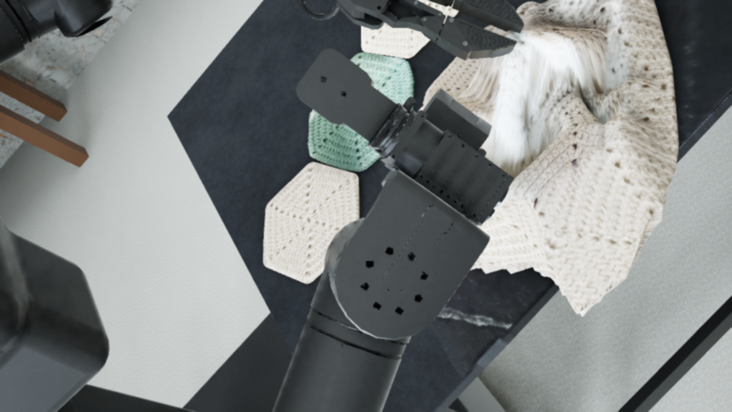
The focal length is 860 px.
> Compute the depth of the beige crocheted hexagon seen at (319, 187) in camera coordinates. Use a full sentence.
Seen from the camera, the beige crocheted hexagon seen at (319, 187) lies at a depth of 110.9 centimetres.
> Work out which of the spot at (705, 64) and the spot at (253, 398) is closer to the camera. Use a full sentence.
The nearer to the camera, of the spot at (705, 64) and the spot at (253, 398), is the spot at (705, 64).
> For this image, determine the depth of the spot at (684, 378). Use a full sentence.
The estimated depth of the spot at (684, 378) from the camera is 149.1 centimetres.
> What distance separates the spot at (588, 68) from the camera? Use a full sentence.
In this image, the depth of the spot at (588, 68) is roughly 88.4 centimetres.
> Quick one: depth of the spot at (643, 118)? Use a full sentence.
The range from the camera to the spot at (643, 118) is 87.3 centimetres.
> Of the spot at (558, 18) and the spot at (347, 364), is the latter farther from the camera? Return a boolean.
false
